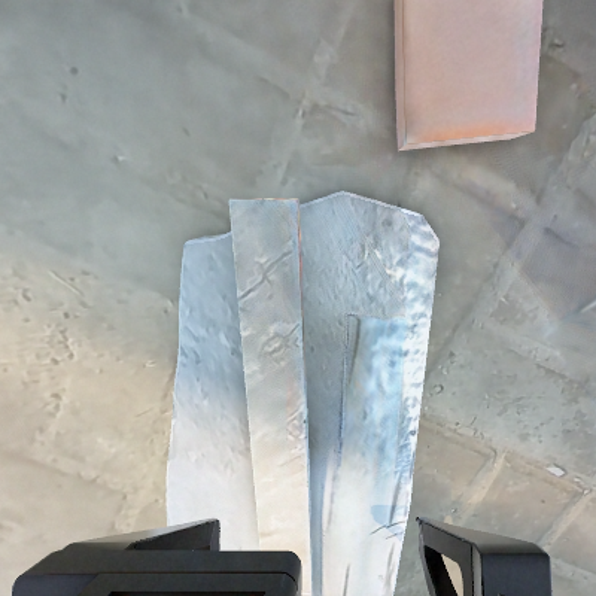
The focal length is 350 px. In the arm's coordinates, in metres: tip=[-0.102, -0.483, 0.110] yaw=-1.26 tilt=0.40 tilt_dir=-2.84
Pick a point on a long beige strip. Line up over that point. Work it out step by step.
Long beige strip: at (280, 279)
Spot straight below the gripper: (330, 391)
Offset right in the picture ≈ -0.028 m
Offset up in the picture ≈ 0.099 m
Picture right, in the arm's axes = (cos(yaw), sin(yaw)) = (cos(-1.26), sin(-1.26)) = (0.306, -0.952)
Picture up, in the arm's axes = (-sin(yaw), cos(yaw)) = (0.952, 0.306)
Move = offset right × picture right + offset up × picture up = -0.028 × (0.306, -0.952) + 0.099 × (0.952, 0.306) = (0.086, 0.057) m
Target = tip + move = (-0.102, -0.483) + (0.086, 0.057) = (-0.016, -0.426) m
Distance to move = √(0.086² + 0.057²) = 0.103 m
Already lined up (within 0.02 m)? 0.103 ≥ 0.02, so no
